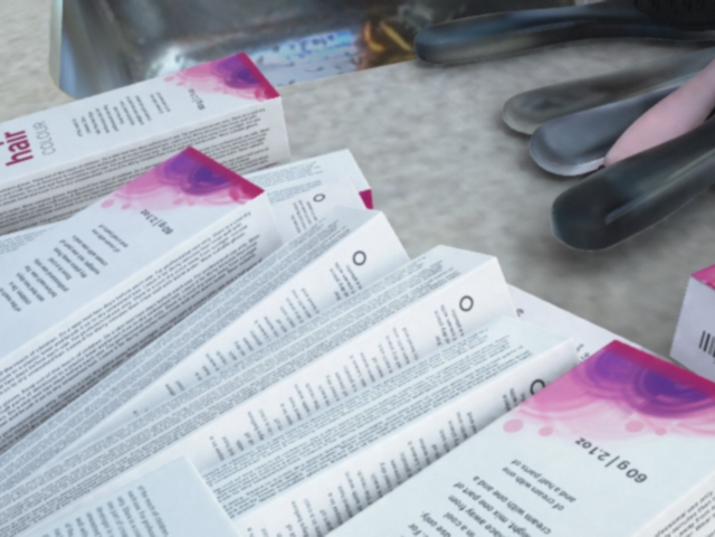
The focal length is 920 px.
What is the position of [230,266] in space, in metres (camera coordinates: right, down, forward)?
(-0.039, -0.001, 0.279)

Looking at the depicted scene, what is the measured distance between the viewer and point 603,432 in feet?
0.605

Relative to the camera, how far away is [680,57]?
17.87 inches

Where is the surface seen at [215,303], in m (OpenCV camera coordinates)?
(-0.040, 0.010, 0.260)

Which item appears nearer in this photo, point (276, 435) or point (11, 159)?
point (276, 435)

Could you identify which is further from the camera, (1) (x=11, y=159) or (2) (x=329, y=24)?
(2) (x=329, y=24)

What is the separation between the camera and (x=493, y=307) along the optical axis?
23.7 centimetres

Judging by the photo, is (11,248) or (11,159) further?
(11,159)

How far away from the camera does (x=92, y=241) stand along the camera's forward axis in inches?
10.82

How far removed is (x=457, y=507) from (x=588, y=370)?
0.047 m

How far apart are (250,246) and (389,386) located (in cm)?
8.2

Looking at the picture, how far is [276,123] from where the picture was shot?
14.40 inches

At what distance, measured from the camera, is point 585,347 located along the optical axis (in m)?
0.281

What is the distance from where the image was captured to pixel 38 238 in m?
0.282

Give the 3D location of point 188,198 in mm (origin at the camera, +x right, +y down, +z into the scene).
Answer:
(-52, -21, 281)

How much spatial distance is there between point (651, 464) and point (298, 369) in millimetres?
84

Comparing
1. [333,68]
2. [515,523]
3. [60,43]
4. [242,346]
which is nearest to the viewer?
[515,523]

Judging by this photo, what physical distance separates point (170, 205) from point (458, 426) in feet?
0.410

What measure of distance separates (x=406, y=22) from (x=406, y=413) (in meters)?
0.723

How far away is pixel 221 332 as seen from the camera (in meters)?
0.238

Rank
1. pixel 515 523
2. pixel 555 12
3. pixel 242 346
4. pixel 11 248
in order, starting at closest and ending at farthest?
1. pixel 515 523
2. pixel 242 346
3. pixel 11 248
4. pixel 555 12

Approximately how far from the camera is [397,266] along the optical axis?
0.258m

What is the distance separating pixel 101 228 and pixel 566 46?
0.303 m
